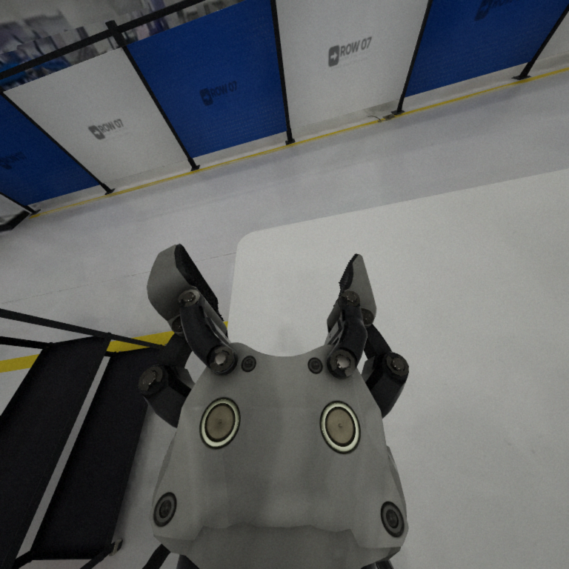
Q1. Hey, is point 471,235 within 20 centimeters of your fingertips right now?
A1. No.

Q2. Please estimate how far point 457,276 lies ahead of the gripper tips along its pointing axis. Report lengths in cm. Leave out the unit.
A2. 9.5

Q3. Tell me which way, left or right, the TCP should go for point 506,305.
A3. right

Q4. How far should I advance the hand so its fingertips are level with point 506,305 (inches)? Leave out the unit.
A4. 1.5

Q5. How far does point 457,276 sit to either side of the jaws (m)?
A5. 0.311 right

